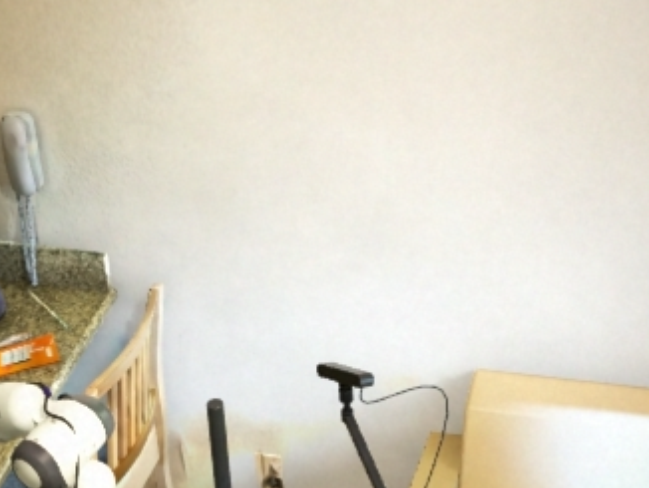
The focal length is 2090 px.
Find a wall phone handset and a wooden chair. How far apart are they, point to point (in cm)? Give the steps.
Wall phone handset: at (26, 142), depth ~ 491.6 cm
Wooden chair: at (148, 421), depth ~ 509.4 cm
Difference across the image ~ 71.2 cm
Depth difference = 509.4 - 491.6 = 17.8 cm
Distance = sqrt(difference across the image**2 + depth difference**2) = sqrt(71.2**2 + 17.8**2) = 73.4 cm
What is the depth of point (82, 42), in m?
4.735
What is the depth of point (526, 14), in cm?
437.2
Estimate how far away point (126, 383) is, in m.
4.897
